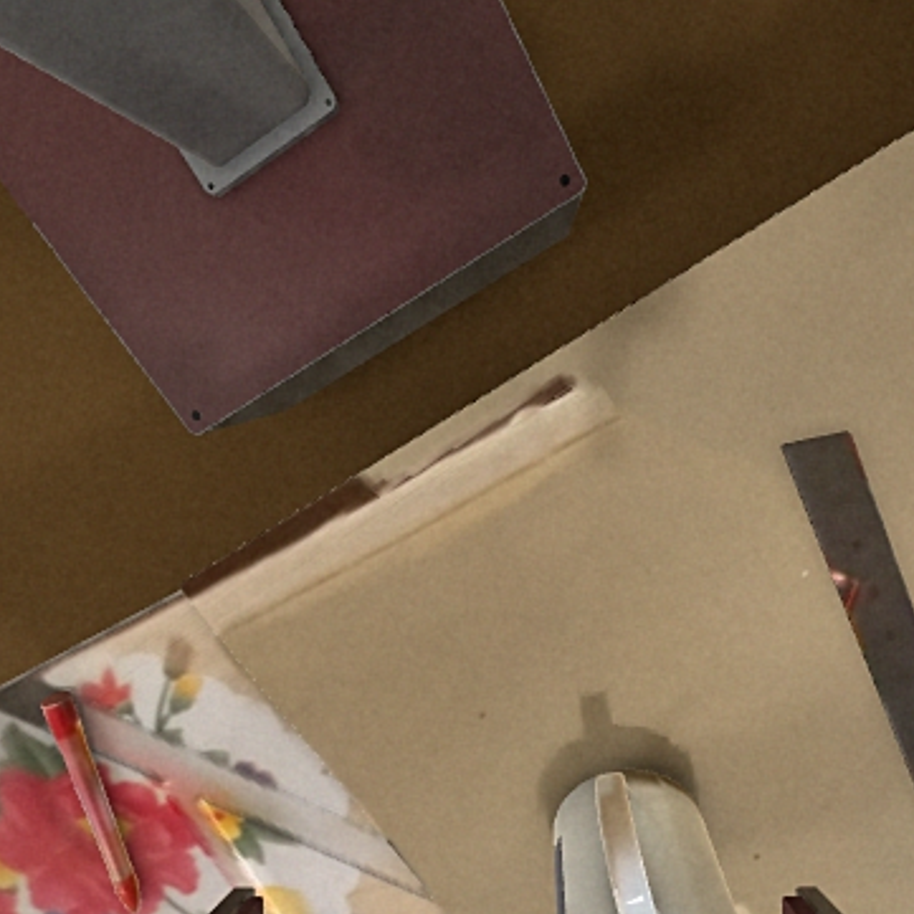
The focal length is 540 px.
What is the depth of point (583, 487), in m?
0.242
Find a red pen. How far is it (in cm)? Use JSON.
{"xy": [105, 824], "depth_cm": 29.4}
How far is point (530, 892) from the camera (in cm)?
31.5
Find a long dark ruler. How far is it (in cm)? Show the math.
Location: (857, 560)
Opposite edges: (853, 632), (913, 609)
Apparent span = sqrt((913 - 853)^2 + (632 - 609)^2) = 64 px
Physical span ≈ 3.0 cm
Distance from the camera = focal length * physical span / apparent span = 540 * 3.0 / 64 = 25.3 cm
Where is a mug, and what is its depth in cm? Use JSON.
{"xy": [654, 857], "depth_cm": 23.4}
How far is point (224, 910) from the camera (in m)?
0.083
